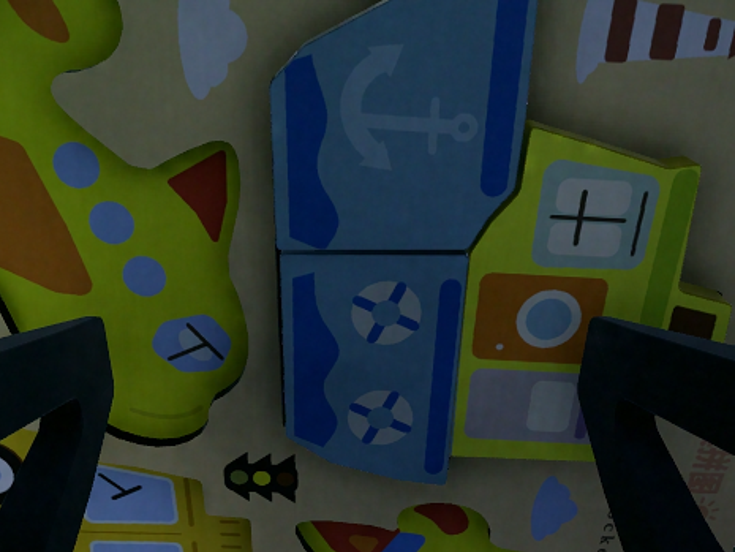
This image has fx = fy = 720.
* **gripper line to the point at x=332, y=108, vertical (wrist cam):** 3.5 centimetres up
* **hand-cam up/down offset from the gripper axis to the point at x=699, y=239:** 1.2 centimetres up
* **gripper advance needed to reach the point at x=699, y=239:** 1.9 centimetres
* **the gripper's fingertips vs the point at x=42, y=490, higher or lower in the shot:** Higher
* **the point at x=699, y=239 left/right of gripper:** Right
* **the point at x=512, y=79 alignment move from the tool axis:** 2.5 centimetres to the right and 3.9 centimetres up
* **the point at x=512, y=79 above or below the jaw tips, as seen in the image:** Above
